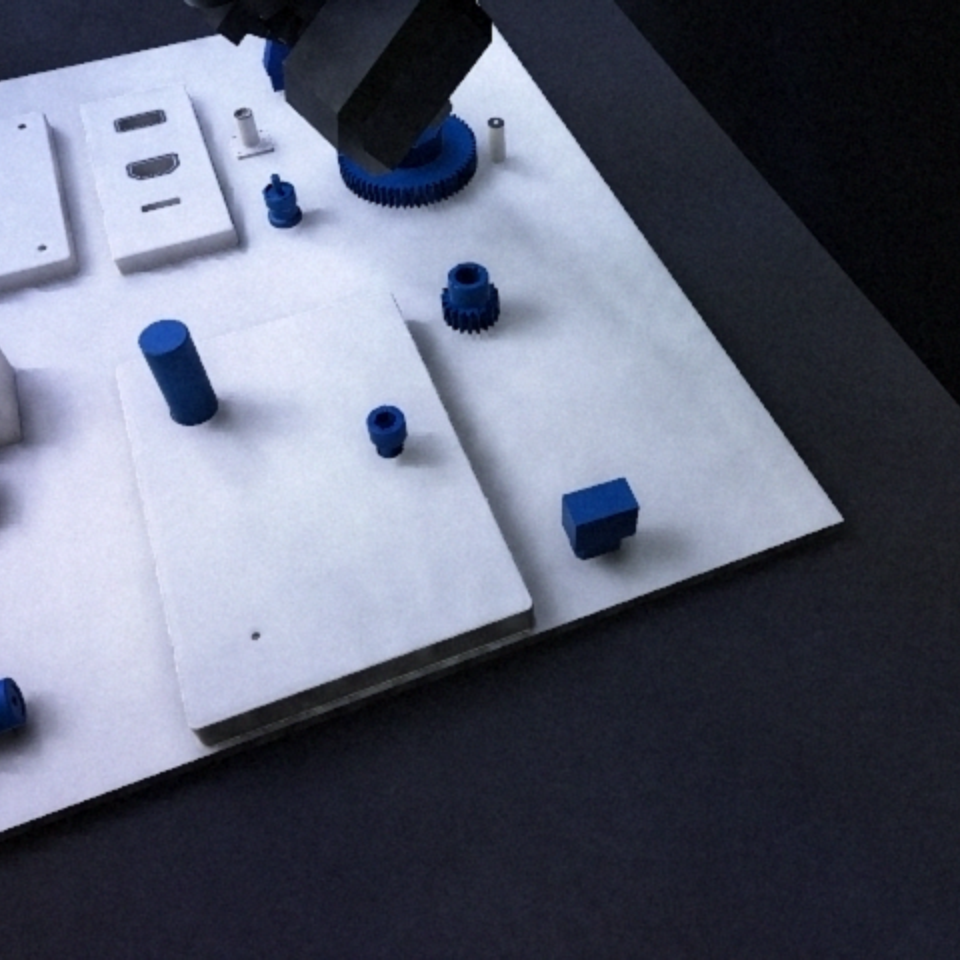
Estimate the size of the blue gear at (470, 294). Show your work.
Real size ≈ 2.7 cm
Endpoints: (470, 262), (470, 334)
Size in the image = 334 − 262 = 72 px
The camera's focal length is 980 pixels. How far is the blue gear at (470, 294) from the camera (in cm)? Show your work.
Distance from the camera = focal length × real size / size in the image = 980 × 2.7 / 72 = 36.8 cm
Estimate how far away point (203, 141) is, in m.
0.443
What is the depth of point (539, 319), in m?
0.387
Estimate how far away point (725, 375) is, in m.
0.369
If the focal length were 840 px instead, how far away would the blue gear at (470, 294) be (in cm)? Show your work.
Distance from the camera = focal length × real size / size in the image = 840 × 2.7 / 72 = 31.5 cm
